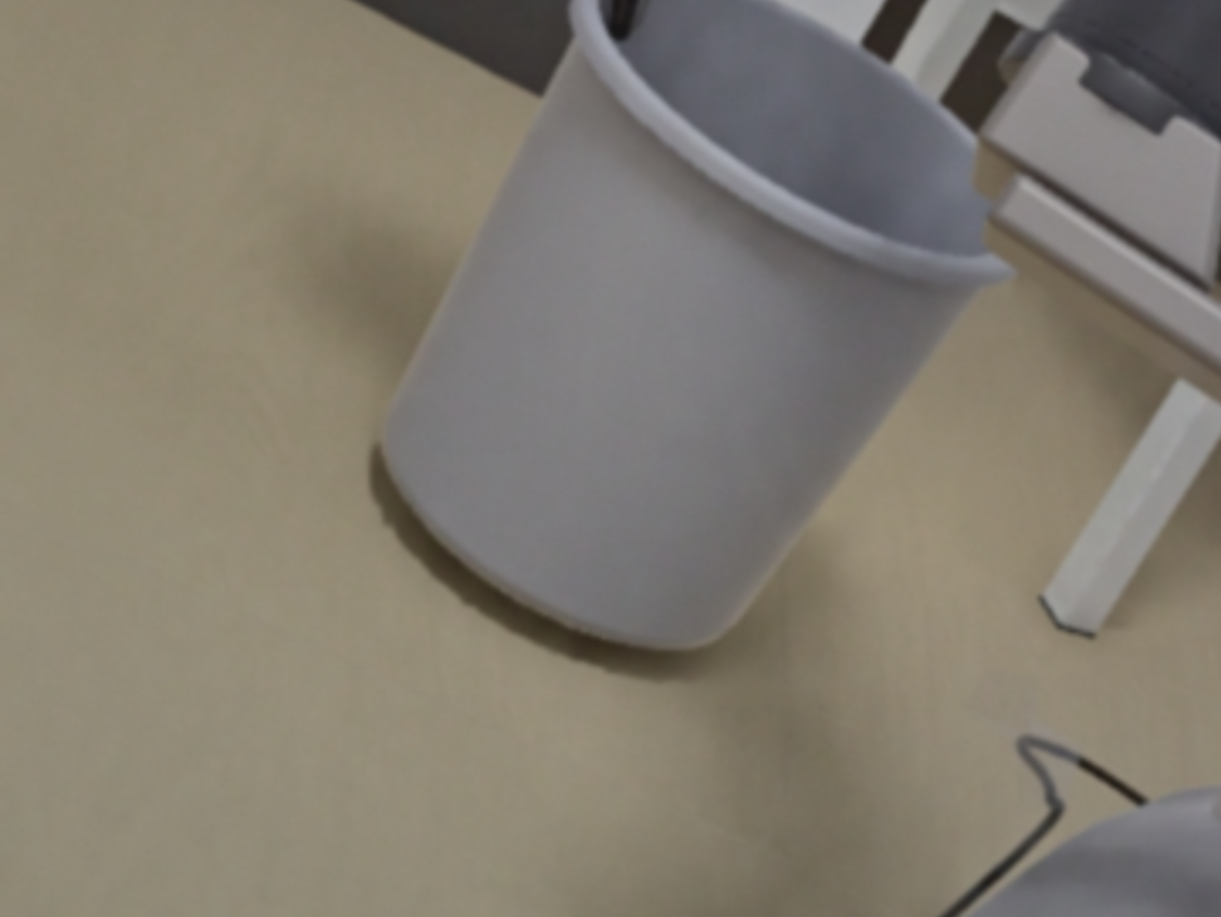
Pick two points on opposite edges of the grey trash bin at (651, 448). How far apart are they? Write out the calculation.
True size ~ 30.8 cm
Opposite edges: (553, 618), (843, 37)
Size in pixels = sqrt((843 - 553)**2 + (618 - 37)**2) = 649 px
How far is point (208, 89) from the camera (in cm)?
209.9
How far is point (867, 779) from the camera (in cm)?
182.7
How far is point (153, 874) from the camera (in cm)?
147.1
